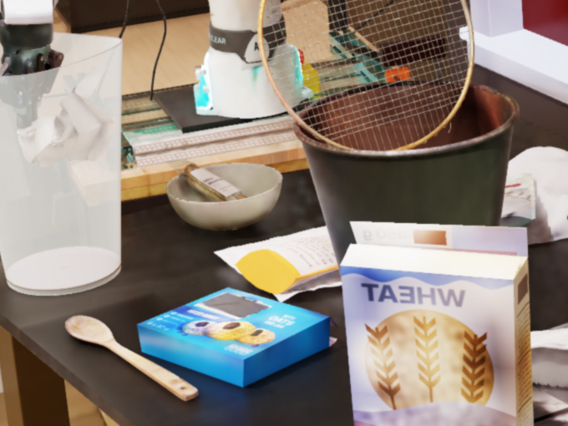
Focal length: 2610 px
Q1. what depth is the clear bin seen at <32, 191> at
No need to be exact.
A1. That's 3.4 meters.

Q2. Which is farther out, the badminton racket seen at <302, 124> or the spot at <404, 340>?
A2. I'd go with the badminton racket seen at <302, 124>.

Q3. the blue snack box seen at <199, 327> or the printed food box seen at <464, 342> nearer to camera
A3. That's the printed food box.

Q4. between the spot at <431, 122> and the spot at <189, 39> which is further from camera
A4. Farther: the spot at <189, 39>

Q5. dist the wooden spoon seen at <89, 327> to the clear bin seen at <32, 191>? No need to be exact.
A5. roughly 0.2 meters

Q6. Could you tell me how far apart the blue snack box seen at <199, 327> and the spot at <431, 122> really are? No need to be exact.
A6. Roughly 0.4 meters.

Q7. Where along the depth axis is the wooden spoon seen at <89, 327>, counting from the camera? No need to be exact.
A7. The depth is 3.4 meters.

Q8. What's the distance to the pouch seen at <281, 263> from the camera position? No need to be exact.
A8. 3.4 meters.

